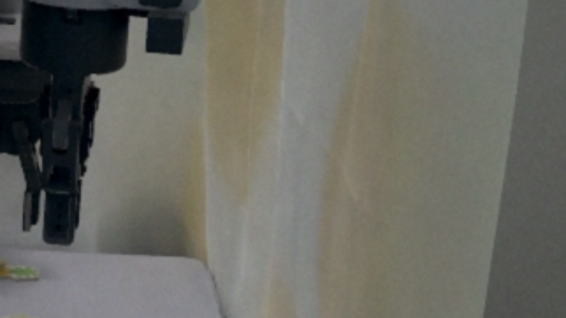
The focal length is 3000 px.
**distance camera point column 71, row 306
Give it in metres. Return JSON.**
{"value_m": 2.67}

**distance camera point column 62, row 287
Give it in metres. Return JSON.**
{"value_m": 2.73}

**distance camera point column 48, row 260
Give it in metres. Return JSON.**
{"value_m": 2.80}

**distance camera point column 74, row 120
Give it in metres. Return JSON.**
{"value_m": 2.08}

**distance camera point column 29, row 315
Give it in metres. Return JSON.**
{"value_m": 2.64}

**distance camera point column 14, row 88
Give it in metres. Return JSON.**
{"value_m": 2.62}

